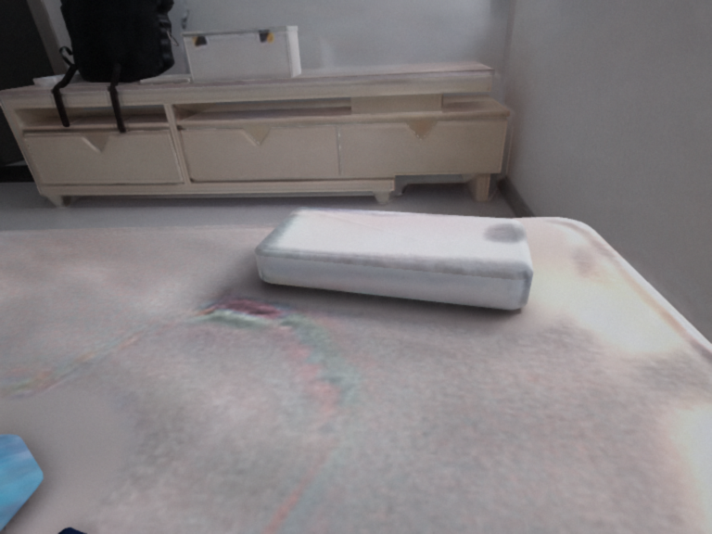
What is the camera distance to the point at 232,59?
133.0 cm

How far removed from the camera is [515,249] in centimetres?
20.9

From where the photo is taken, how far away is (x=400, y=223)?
0.24 meters

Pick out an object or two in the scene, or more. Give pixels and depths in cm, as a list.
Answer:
- white case (271, 52): 130.9 cm
- backpack (113, 48): 138.9 cm
- white rounded box (459, 249): 21.1 cm

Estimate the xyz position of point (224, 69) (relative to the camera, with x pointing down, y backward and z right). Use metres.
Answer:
(-0.653, -1.346, -0.433)

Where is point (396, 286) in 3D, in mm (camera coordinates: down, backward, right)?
(10, -208, 21)

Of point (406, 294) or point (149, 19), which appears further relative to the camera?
point (149, 19)

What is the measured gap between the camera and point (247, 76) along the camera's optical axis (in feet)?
4.43

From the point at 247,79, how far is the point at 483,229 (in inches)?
53.08

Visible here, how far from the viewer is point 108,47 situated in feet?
4.55

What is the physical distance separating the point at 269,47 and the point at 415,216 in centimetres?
128.5

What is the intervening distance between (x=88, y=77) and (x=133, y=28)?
268 mm

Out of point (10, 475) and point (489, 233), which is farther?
point (489, 233)

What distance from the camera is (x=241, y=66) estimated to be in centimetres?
133.7

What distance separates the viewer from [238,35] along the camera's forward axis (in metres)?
1.29

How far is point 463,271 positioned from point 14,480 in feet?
0.60

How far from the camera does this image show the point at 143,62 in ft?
4.72

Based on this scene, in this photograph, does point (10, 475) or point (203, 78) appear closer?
point (10, 475)
